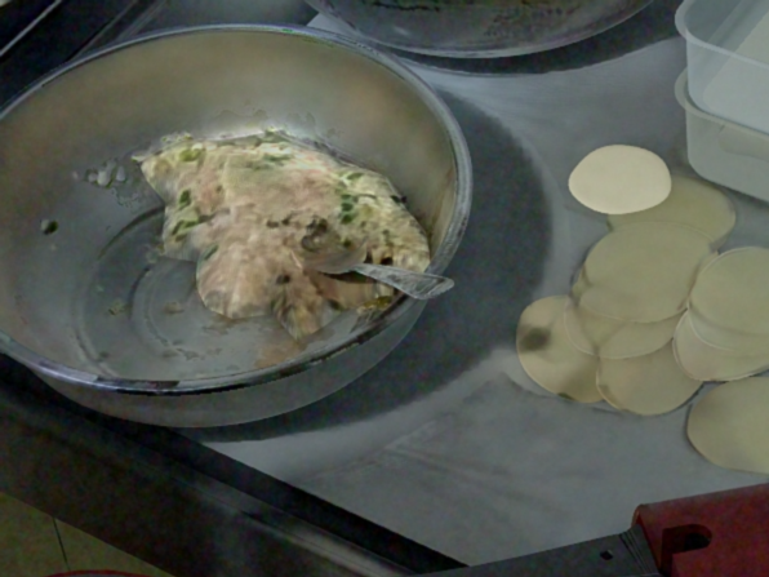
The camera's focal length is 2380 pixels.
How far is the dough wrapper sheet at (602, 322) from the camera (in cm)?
124.5
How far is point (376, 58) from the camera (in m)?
1.24
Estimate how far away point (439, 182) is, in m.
1.21
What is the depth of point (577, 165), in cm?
129.1
